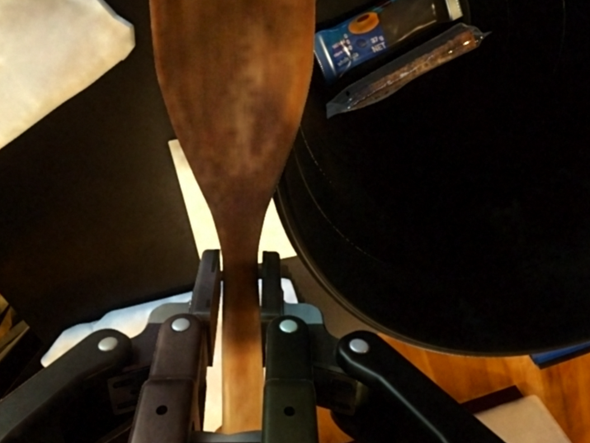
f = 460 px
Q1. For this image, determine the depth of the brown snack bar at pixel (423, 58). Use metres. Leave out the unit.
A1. 0.417

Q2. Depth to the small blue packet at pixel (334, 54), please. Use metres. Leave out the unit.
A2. 0.420

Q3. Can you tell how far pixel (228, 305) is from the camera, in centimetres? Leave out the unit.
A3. 16.8

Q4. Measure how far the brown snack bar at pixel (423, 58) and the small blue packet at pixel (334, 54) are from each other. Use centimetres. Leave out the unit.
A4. 8.0

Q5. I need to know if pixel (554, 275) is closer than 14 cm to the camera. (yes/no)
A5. no

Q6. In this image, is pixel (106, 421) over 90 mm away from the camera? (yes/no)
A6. yes

